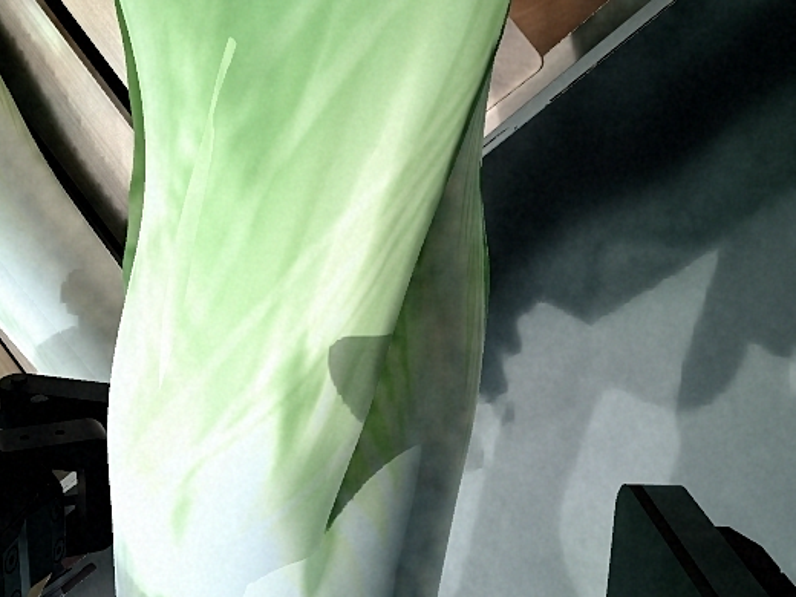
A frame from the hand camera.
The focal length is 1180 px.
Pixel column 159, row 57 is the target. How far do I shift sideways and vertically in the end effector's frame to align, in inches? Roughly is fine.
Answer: Left 1in, up 2in.
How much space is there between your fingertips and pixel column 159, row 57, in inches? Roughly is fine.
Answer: About 4in.
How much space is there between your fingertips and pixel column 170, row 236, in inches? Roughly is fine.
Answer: About 3in.
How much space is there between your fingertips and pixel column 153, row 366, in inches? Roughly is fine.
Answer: About 3in.
